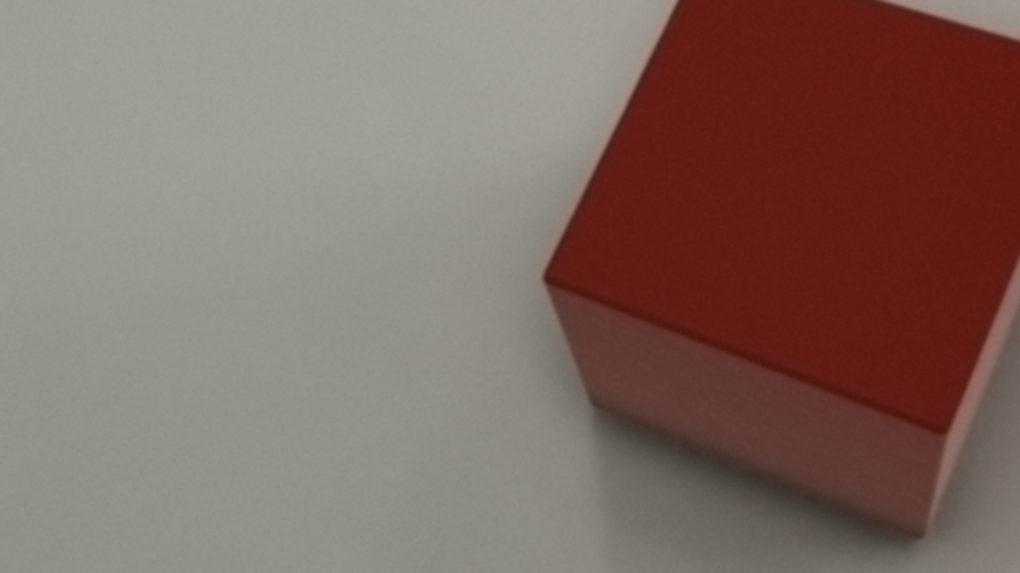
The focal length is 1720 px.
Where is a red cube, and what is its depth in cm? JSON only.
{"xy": [807, 337], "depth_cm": 18.6}
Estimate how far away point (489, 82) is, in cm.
26.3
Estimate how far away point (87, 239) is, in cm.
26.9
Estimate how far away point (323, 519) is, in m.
0.24
